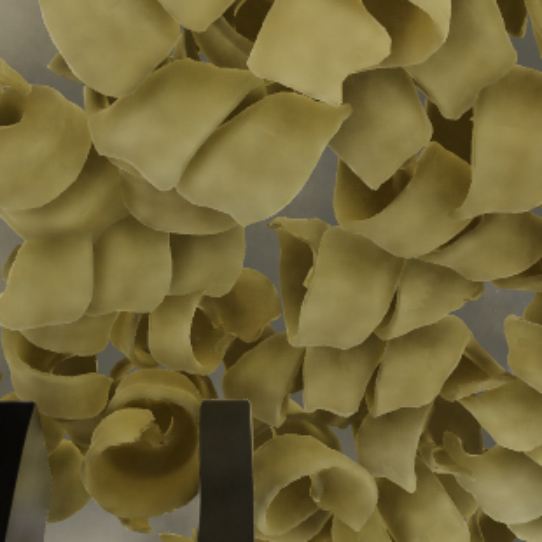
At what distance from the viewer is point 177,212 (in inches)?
4.48

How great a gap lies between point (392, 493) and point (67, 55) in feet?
0.323

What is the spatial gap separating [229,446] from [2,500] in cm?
3.1

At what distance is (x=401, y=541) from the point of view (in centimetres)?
14.8

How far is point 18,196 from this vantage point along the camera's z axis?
0.345 feet

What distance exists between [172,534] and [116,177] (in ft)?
0.272

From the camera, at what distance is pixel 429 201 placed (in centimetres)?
10.8

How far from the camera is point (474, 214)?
0.337 feet

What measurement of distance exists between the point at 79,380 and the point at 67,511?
0.027 m

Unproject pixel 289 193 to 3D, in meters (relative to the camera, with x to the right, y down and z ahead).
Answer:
(0.002, -0.008, 0.089)

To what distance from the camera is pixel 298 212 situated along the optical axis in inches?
5.24

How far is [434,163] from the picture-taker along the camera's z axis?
0.109m

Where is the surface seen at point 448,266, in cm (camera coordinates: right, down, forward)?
(2.4, -0.1, 11.8)

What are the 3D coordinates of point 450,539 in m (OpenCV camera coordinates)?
(0.029, 0.044, 0.147)

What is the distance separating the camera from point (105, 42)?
0.081 m

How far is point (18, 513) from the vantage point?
4.52 inches
